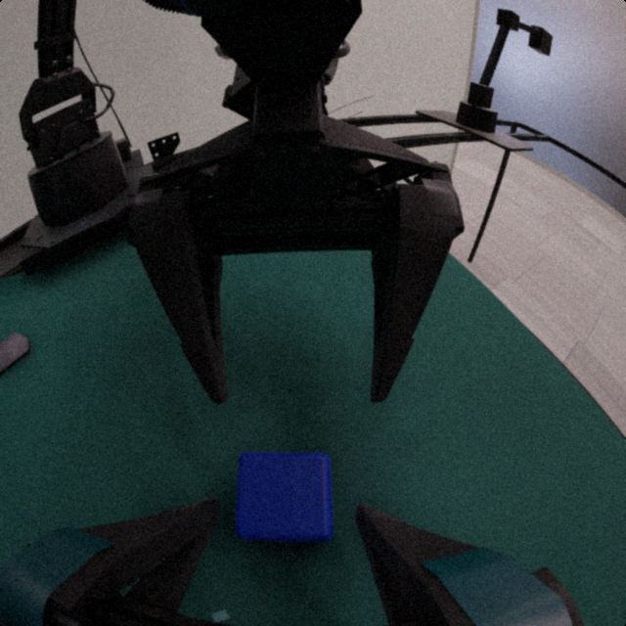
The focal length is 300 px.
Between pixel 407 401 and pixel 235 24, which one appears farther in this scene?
pixel 407 401

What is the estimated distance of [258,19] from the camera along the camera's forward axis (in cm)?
6.9

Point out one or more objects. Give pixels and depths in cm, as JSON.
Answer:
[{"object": "blue block", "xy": [279, 494], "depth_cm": 10.9}]

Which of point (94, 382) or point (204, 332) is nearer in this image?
point (204, 332)

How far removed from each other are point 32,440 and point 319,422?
0.220m

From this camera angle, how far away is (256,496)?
0.355 feet

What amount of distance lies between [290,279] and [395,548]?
0.211 meters

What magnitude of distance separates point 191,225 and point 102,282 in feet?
0.701

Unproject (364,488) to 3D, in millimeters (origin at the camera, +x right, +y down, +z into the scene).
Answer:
(28, 95, 144)

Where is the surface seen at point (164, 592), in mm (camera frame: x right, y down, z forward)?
(-52, 98, 65)

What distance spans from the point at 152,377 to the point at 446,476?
0.200 metres

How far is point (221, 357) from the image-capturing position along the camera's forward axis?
138mm

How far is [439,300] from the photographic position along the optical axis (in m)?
0.234

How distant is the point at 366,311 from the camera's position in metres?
0.227

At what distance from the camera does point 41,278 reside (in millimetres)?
268

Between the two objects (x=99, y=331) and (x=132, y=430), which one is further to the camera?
(x=99, y=331)

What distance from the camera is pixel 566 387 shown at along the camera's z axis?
17.3 cm

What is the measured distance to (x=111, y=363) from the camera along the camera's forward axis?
0.195m
